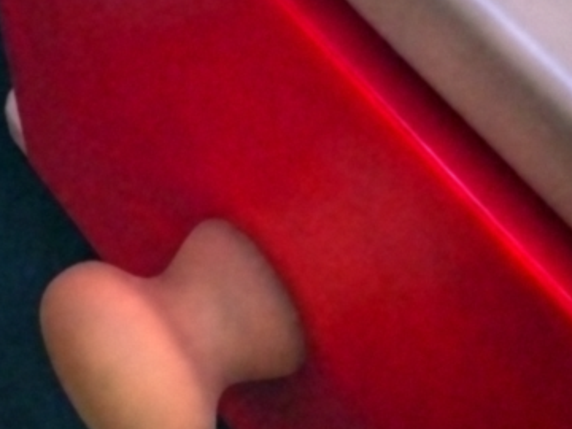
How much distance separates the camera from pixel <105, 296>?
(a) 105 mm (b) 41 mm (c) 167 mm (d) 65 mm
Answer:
(a) 105 mm
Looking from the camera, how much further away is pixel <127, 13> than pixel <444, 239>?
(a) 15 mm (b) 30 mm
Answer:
(b) 30 mm
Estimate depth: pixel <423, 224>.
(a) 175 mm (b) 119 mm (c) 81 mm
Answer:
(c) 81 mm
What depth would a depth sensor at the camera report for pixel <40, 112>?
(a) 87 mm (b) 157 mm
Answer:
(b) 157 mm
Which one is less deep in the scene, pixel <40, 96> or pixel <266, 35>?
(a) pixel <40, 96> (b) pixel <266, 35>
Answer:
(b) pixel <266, 35>
